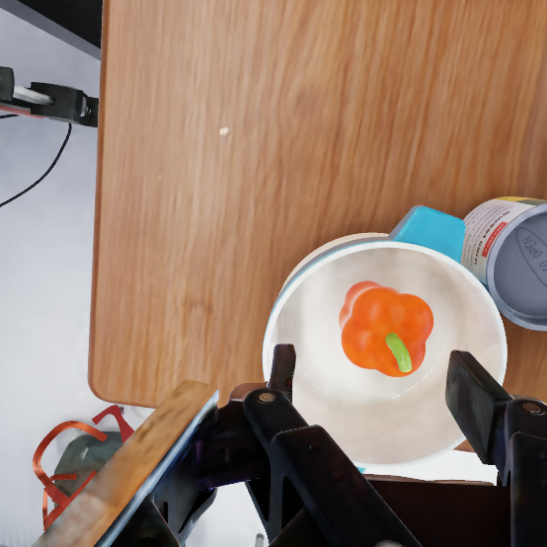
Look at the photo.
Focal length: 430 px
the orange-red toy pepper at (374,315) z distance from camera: 217 mm
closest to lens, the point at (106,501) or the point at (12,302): The point at (106,501)
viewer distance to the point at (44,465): 1205 mm
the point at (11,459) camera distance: 1205 mm
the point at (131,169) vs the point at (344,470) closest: The point at (344,470)
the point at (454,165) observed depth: 253 mm
